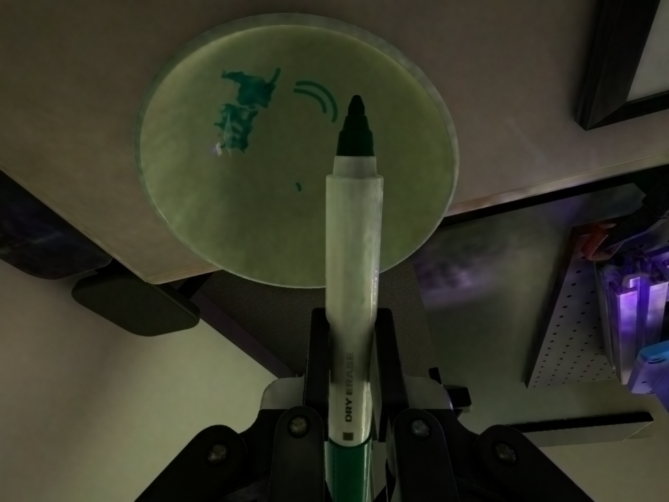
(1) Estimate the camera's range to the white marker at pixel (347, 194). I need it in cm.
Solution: About 9.1cm
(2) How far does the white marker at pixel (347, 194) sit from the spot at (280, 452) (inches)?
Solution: About 2.6in
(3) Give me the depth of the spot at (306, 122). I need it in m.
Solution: About 0.201m
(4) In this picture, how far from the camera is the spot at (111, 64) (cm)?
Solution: About 18.0cm
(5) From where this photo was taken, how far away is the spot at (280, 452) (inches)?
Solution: About 2.9in
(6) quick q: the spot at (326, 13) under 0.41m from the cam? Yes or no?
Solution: Yes
